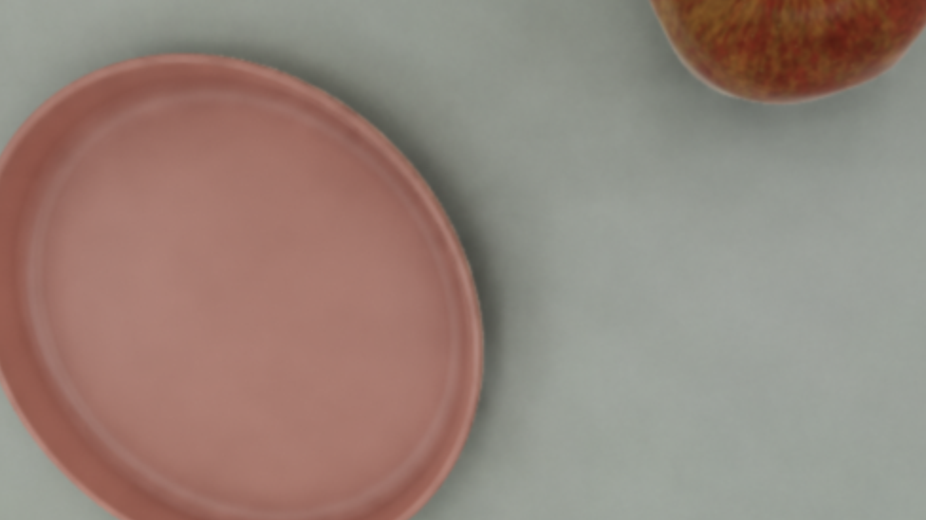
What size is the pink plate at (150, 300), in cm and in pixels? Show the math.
Actual size ≈ 20.1 cm
Edge pixels: (32, 113), (423, 504)
Size in pixels = sqrt((423 - 32)^2 + (504 - 113)^2) = 553 px
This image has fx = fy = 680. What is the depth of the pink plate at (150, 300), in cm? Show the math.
Distance from the camera = focal length * actual size / size in pixels = 680 * 20.1 / 553 = 24.7 cm
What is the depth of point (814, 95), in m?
0.175
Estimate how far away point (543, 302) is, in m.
0.254
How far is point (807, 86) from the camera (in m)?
0.168
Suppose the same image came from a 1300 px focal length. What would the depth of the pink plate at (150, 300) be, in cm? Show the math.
Distance from the camera = focal length * actual size / size in pixels = 1300 * 20.1 / 553 = 47.3 cm
